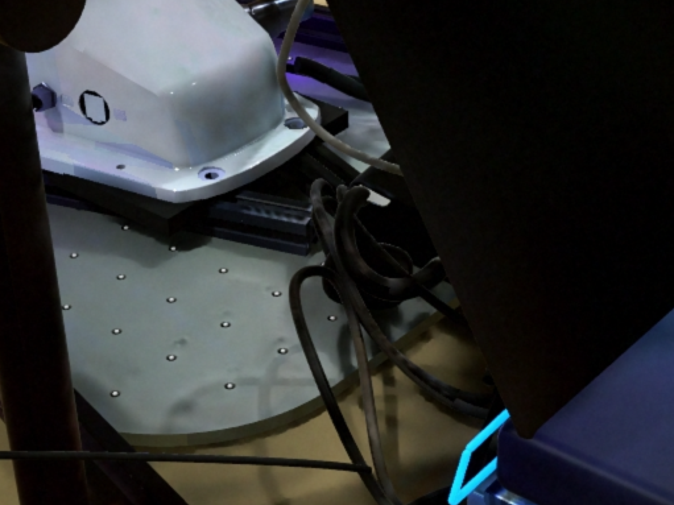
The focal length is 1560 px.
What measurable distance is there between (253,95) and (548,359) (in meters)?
0.373

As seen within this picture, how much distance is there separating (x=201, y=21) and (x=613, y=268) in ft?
1.204

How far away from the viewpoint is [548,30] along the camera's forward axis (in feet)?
2.196

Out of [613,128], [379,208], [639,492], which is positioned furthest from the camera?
[379,208]

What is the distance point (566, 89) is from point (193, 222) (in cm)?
32.3

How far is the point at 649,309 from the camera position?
69.2 centimetres

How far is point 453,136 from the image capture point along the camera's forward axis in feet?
2.040

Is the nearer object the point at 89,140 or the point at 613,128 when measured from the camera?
the point at 613,128

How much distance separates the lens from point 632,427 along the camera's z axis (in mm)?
633

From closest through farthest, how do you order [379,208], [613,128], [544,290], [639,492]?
[639,492], [544,290], [613,128], [379,208]

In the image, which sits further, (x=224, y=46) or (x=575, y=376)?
(x=224, y=46)

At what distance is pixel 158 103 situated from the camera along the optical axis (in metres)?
0.924

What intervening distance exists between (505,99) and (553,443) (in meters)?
0.143

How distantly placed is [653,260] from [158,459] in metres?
0.237

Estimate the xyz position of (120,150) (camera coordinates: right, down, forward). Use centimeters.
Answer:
(-13.3, -6.3, 96.0)

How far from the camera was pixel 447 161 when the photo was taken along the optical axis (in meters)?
0.618

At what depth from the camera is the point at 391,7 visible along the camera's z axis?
60.8 cm

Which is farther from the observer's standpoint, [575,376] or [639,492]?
[575,376]

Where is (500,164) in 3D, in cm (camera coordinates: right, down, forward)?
(6.7, -3.6, 63.9)

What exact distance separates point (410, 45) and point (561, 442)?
0.558 feet

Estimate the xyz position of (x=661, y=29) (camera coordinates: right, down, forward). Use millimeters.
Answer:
(151, -104, 724)

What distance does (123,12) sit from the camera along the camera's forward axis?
36.67 inches

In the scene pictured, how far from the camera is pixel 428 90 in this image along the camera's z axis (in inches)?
24.24
